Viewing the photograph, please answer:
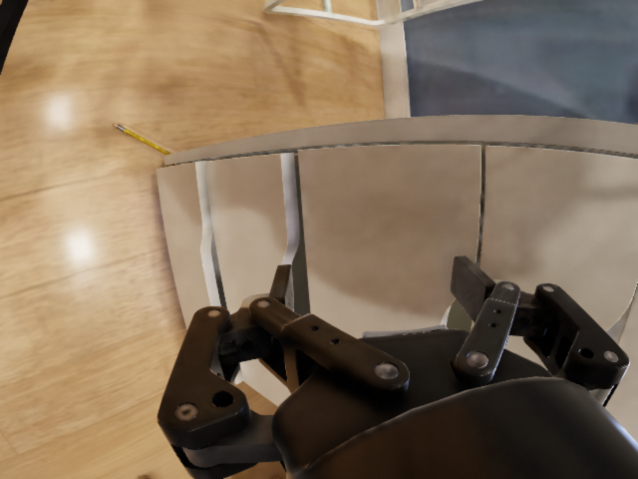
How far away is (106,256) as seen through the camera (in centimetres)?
41.4

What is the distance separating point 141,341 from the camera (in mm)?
471

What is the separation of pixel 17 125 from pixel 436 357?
1.742ft

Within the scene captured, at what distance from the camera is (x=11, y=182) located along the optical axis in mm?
281

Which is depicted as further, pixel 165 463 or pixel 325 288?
pixel 165 463

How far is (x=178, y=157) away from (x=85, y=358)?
1.201 ft

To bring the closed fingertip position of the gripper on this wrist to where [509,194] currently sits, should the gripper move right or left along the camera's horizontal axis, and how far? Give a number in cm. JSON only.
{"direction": "right", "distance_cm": 7.9}

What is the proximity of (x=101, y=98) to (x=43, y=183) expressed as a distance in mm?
154

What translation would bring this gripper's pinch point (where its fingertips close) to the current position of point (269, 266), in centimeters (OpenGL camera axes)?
(-7.8, -1.1, -13.5)

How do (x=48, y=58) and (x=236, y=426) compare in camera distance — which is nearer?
(x=236, y=426)

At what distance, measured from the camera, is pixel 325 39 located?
70.3cm

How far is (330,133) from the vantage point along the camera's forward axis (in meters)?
0.230

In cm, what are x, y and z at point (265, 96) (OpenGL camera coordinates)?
(-11.2, 29.9, -60.2)

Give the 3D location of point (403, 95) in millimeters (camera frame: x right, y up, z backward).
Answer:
(267, 456, -896)

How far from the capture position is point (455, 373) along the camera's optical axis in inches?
2.88

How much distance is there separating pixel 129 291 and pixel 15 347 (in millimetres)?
227

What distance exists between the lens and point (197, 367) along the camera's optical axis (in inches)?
3.13

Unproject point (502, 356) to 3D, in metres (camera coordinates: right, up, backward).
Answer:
(0.056, -0.035, -0.079)

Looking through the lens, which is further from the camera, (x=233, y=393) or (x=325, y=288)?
(x=325, y=288)

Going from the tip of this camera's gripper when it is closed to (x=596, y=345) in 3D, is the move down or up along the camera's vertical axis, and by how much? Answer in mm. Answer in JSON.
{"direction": "down", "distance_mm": 18}

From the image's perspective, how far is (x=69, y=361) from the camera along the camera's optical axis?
1.207ft

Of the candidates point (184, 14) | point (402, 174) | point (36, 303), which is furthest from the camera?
point (184, 14)

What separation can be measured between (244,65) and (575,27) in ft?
2.859

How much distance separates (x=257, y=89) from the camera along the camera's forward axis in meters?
0.584

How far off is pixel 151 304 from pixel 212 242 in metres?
0.157

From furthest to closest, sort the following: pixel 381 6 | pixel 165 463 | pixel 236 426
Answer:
pixel 381 6, pixel 165 463, pixel 236 426

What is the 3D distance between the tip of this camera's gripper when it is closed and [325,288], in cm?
10.6
